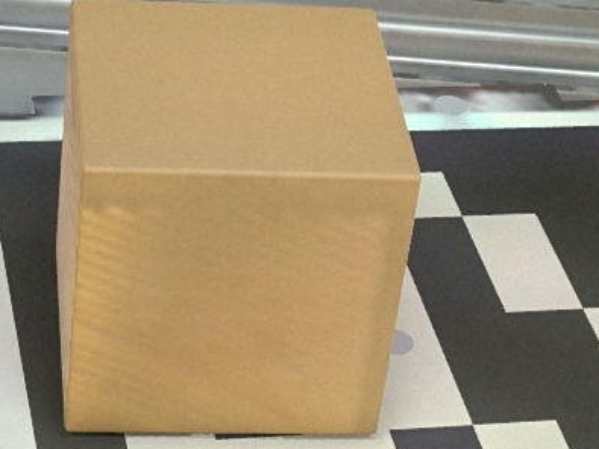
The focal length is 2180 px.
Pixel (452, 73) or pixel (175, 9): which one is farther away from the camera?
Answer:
pixel (452, 73)
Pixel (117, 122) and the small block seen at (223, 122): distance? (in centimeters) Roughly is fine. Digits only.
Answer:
2
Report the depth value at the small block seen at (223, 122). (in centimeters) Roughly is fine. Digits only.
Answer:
38
